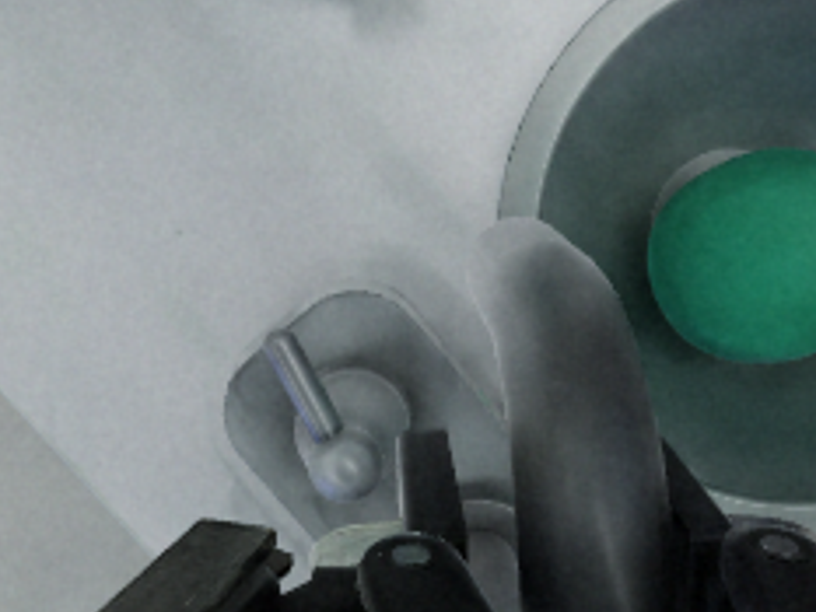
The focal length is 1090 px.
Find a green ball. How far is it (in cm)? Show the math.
Pixel: (772, 281)
Edge pixels: (765, 146), (765, 362)
Span in pixels = 362 - 146 = 216 px
Physical span ≈ 6.1 cm
Distance = focal length × physical span / span in pixels = 1090 × 6.1 / 216 = 30.8 cm
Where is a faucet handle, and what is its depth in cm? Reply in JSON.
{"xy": [372, 400], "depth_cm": 25.1}
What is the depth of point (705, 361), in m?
0.34
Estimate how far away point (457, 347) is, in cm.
29.1
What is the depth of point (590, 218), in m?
0.34
